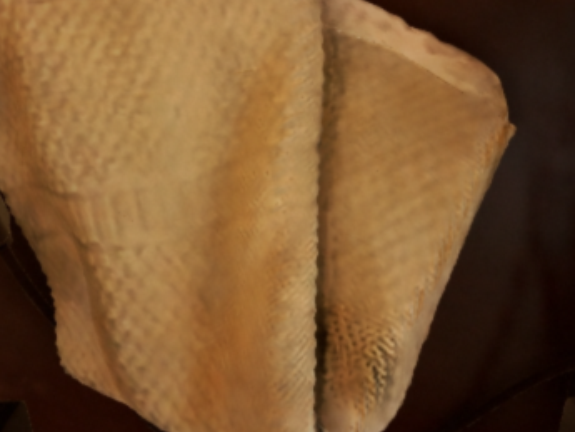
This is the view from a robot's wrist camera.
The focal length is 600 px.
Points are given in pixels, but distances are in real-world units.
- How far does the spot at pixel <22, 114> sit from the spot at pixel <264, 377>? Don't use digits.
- ten centimetres
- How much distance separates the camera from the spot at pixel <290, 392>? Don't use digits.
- fifteen centimetres
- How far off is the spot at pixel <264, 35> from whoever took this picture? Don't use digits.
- sixteen centimetres
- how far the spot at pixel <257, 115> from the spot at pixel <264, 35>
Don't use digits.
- two centimetres
